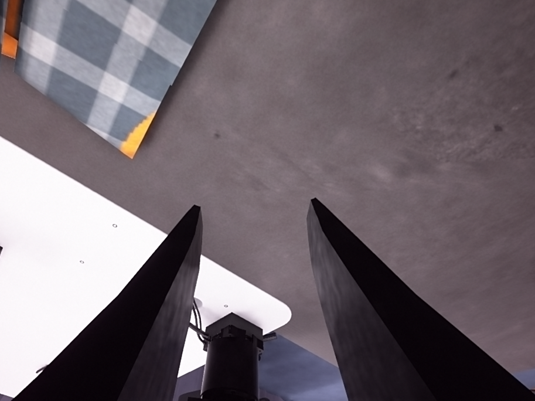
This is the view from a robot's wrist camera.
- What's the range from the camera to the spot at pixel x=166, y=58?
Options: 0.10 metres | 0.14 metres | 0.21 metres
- 0.14 metres
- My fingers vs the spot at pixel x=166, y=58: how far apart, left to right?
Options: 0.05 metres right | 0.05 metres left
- 0.05 metres left
